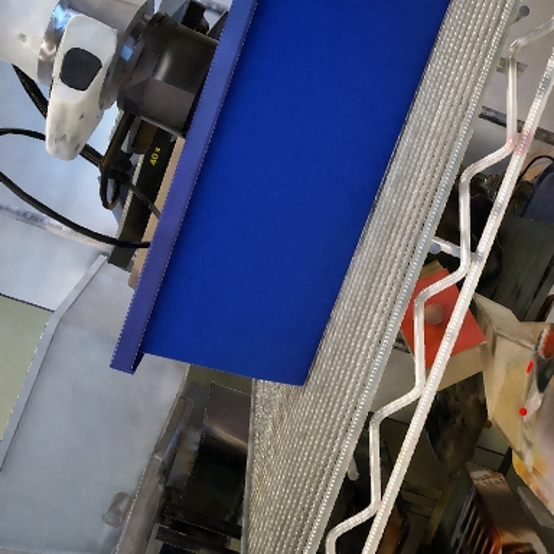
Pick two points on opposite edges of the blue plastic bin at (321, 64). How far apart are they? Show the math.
Real span ≈ 13.6 cm
Opposite edges: (182, 149), (369, 215)
Span in the image = √((369 - 182)² + (215 - 149)²) = 198 px
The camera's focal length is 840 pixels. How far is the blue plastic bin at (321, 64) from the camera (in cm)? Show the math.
Distance = focal length × real span / span in the image = 840 × 13.6 / 198 = 57.7 cm
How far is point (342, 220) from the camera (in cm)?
59.5
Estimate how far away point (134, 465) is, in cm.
141.0
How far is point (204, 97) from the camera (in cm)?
55.1
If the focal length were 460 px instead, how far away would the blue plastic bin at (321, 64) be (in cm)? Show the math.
Distance = focal length × real span / span in the image = 460 × 13.6 / 198 = 31.6 cm
